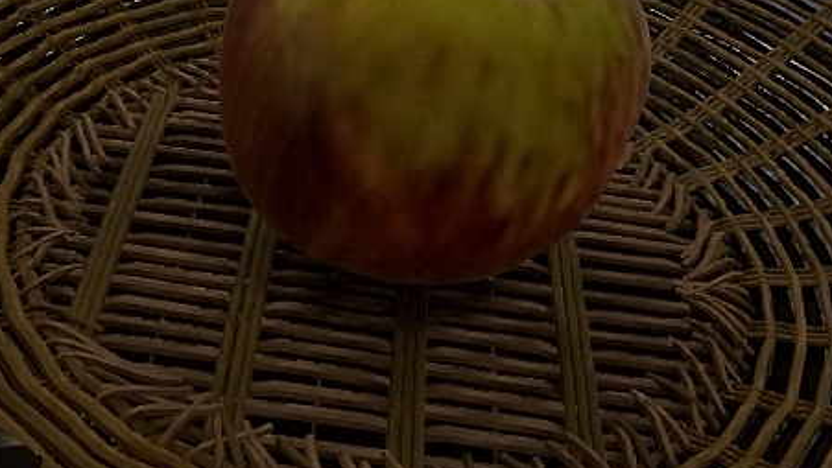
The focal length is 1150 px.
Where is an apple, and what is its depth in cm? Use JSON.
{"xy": [504, 41], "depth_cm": 17.3}
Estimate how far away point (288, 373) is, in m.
0.20
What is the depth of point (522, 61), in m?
0.17
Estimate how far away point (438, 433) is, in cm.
19.2
